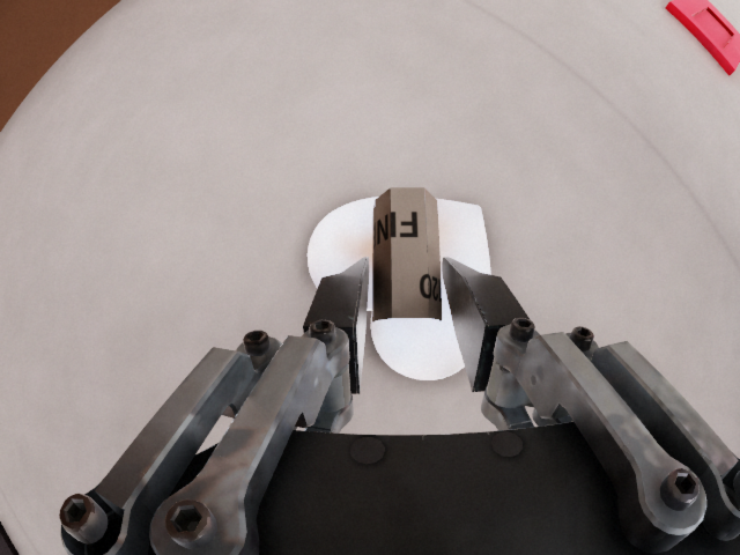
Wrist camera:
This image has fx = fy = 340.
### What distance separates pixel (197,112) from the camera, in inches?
about 7.0 inches

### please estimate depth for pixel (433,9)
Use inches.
about 7.3 inches

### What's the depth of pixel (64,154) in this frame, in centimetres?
about 18.4 centimetres

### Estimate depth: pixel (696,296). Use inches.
about 5.6 inches

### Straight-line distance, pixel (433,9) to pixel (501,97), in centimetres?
about 9.3 centimetres

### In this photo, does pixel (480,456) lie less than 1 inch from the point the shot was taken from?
nope

